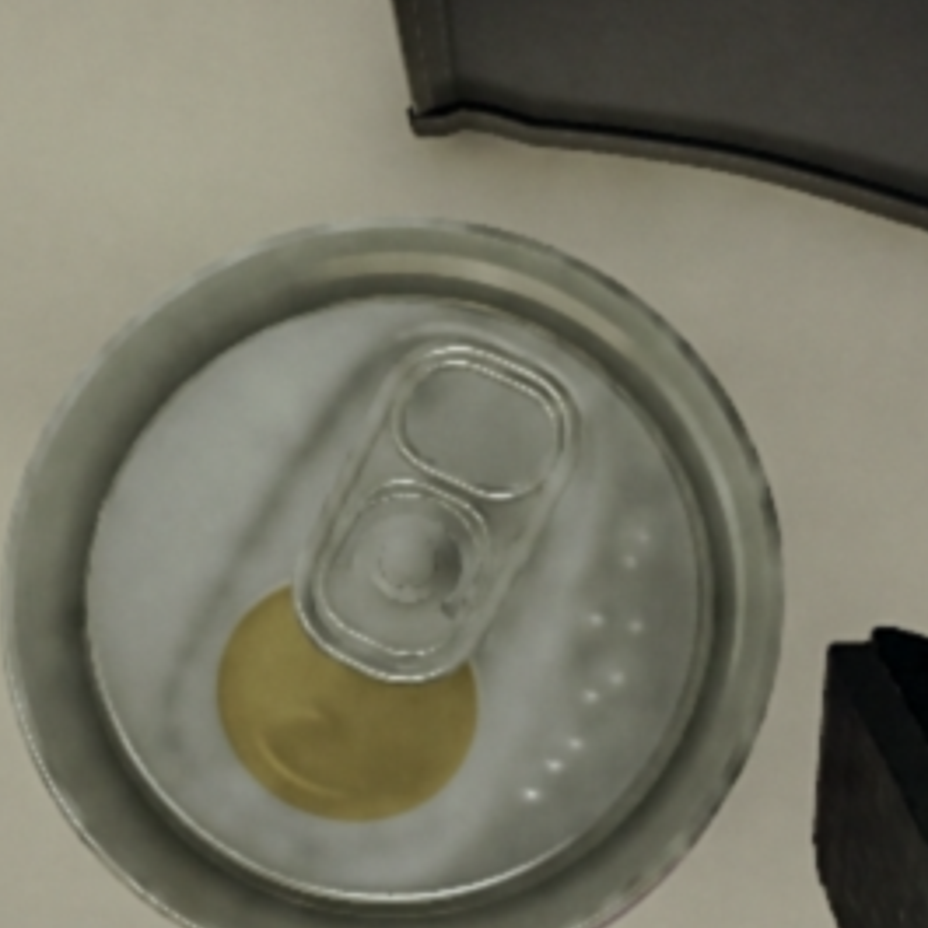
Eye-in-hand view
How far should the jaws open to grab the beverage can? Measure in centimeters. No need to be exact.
5 cm
